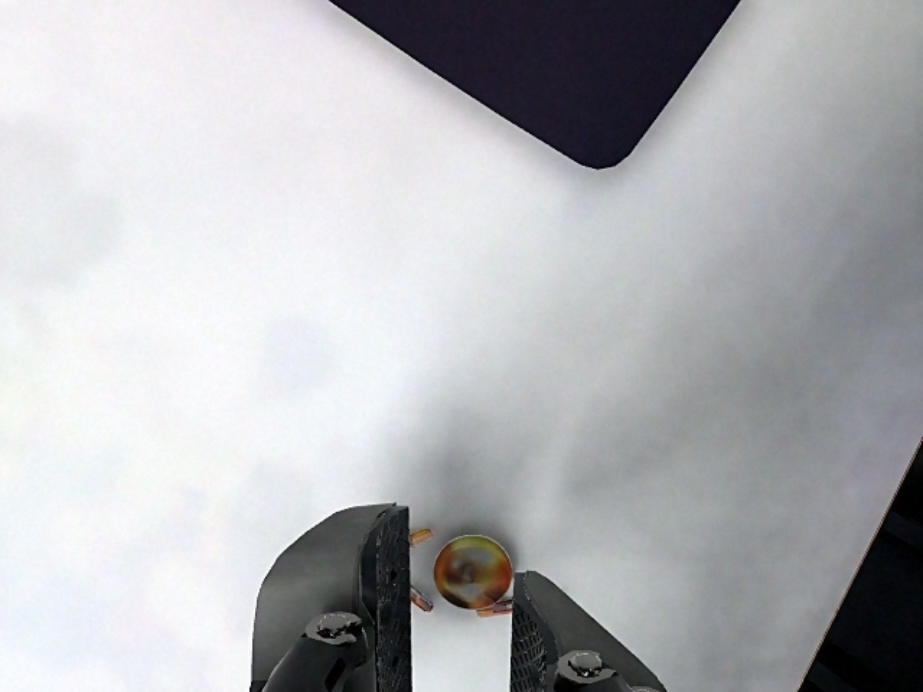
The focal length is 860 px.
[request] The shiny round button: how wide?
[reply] Roughly 19 millimetres.
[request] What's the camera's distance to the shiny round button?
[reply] Its depth is about 209 millimetres.
